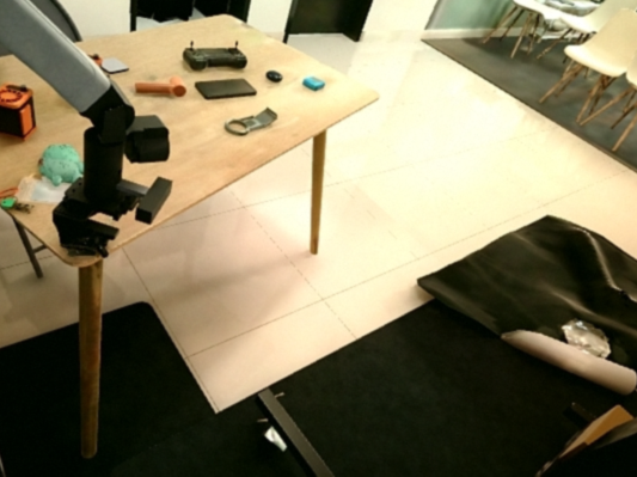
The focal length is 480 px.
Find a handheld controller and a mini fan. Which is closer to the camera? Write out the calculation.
Handheld controller: at (225, 55), depth: about 146.7 cm
Mini fan: at (18, 122), depth: about 97.1 cm
Depths: 97.1 < 146.7
Answer: mini fan
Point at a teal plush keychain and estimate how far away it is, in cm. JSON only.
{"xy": [56, 170], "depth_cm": 91.6}
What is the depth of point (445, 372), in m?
1.791
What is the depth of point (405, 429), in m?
1.578
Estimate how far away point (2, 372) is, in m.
1.411
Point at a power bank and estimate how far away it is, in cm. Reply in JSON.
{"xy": [234, 90], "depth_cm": 137.1}
